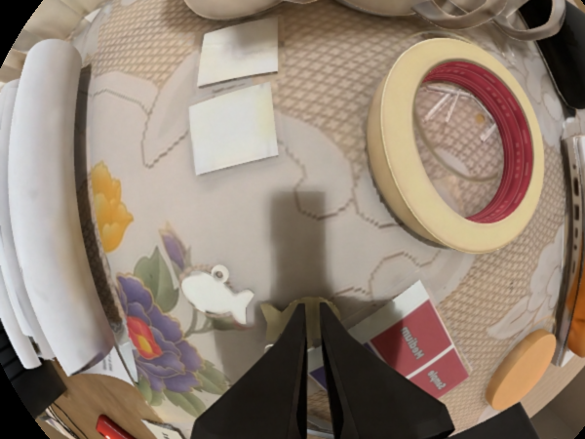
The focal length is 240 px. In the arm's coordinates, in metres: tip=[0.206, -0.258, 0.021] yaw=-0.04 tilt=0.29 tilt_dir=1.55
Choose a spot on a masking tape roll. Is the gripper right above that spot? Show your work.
Masking tape roll: at (395, 114)
Spot straight below the gripper: (312, 304)
Error right in the image ~ 0.037 m
Error up in the image ~ 0.086 m
Image right, in the arm's axes = (cos(yaw), sin(yaw)) = (cos(-0.04), sin(-0.04)) = (0.999, -0.040)
Image up, in the arm's axes = (-sin(yaw), cos(yaw)) = (0.040, 0.999)
Move = error right * image right + error up * image up = 0.037 * (0.999, -0.040) + 0.086 * (0.040, 0.999) = (0.040, 0.084) m
Target = tip + move = (0.206, -0.258) + (0.040, 0.084) = (0.246, -0.174) m
Distance to move = sqrt(0.040**2 + 0.084**2) = 0.093 m
Lined up (within 0.02 m)? 0.093 >= 0.02, so no
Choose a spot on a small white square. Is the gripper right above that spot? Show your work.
Small white square: at (249, 132)
Spot straight below the gripper: (312, 304)
Error right in the image ~ -0.025 m
Error up in the image ~ 0.086 m
Image right, in the arm's axes = (cos(yaw), sin(yaw)) = (cos(-0.04), sin(-0.04)) = (0.999, -0.040)
Image up, in the arm's axes = (-sin(yaw), cos(yaw)) = (0.040, 0.999)
Move = error right * image right + error up * image up = -0.025 * (0.999, -0.040) + 0.086 * (0.040, 0.999) = (-0.022, 0.087) m
Target = tip + move = (0.206, -0.258) + (-0.022, 0.087) = (0.184, -0.171) m
Distance to move = sqrt((-0.022)**2 + 0.087**2) = 0.090 m
Lined up (within 0.02 m)? 0.090 >= 0.02, so no
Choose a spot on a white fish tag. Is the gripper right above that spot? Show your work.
White fish tag: at (212, 301)
Spot straight below the gripper: (312, 304)
Error right in the image ~ -0.053 m
Error up in the image ~ 0.002 m
Image right, in the arm's axes = (cos(yaw), sin(yaw)) = (cos(-0.04), sin(-0.04)) = (0.999, -0.040)
Image up, in the arm's axes = (-sin(yaw), cos(yaw)) = (0.040, 0.999)
Move = error right * image right + error up * image up = -0.053 * (0.999, -0.040) + 0.002 * (0.040, 0.999) = (-0.053, 0.004) m
Target = tip + move = (0.206, -0.258) + (-0.053, 0.004) = (0.153, -0.254) m
Distance to move = sqrt((-0.053)**2 + 0.004**2) = 0.053 m
Lined up (within 0.02 m)? 0.053 >= 0.02, so no
